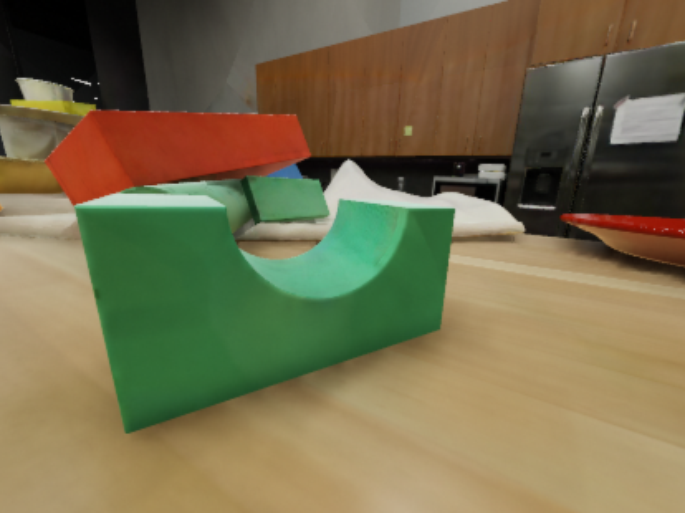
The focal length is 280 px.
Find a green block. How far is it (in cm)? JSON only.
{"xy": [166, 310], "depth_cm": 4.5}
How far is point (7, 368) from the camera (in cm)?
6.0
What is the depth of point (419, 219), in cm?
7.0
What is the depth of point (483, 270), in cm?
15.7
